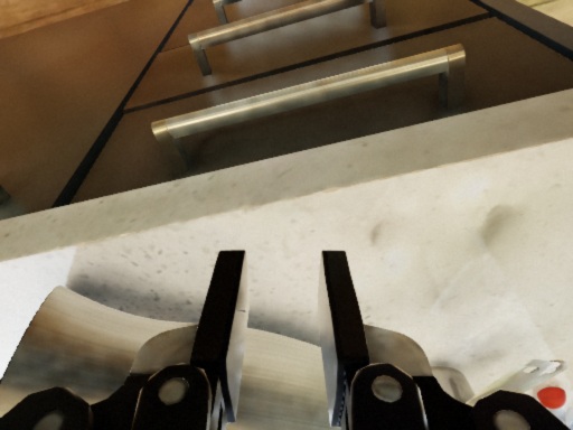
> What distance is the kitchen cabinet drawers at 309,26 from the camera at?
Approximately 385 millimeters.
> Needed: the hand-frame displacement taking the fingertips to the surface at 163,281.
Left 60 millimeters, down 55 millimeters, forward 61 millimeters.
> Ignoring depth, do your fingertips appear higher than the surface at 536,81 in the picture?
No.
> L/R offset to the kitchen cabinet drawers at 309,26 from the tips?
Right 24 millimeters.
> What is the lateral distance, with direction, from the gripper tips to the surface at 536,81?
Right 141 millimeters.
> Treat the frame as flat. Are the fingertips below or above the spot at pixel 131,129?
Below.
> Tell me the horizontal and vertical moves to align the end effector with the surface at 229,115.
Left 30 millimeters, up 9 millimeters.
